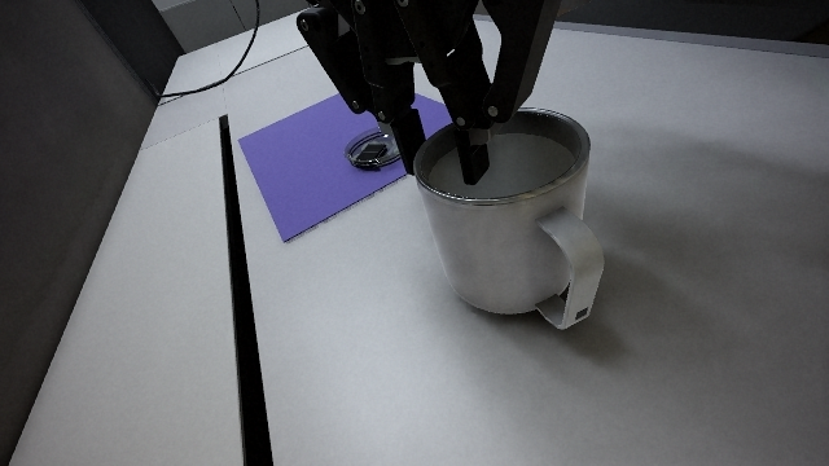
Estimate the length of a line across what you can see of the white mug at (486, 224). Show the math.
True size ~ 7.7 cm
Endpoints: (431, 231), (582, 214)
Size in pixels = sqrt((582 - 431)**2 + (231 - 214)**2) = 152 px
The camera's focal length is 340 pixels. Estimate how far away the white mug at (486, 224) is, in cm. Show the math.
Depth = focal length * true size / size in pixels = 340 * 7.7 / 152 = 17.2 cm
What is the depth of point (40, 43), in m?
0.523
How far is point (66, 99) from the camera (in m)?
0.511
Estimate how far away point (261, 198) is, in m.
0.396
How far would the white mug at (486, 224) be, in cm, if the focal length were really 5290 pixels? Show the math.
Depth = focal length * true size / size in pixels = 5290 * 7.7 / 152 = 268.0 cm
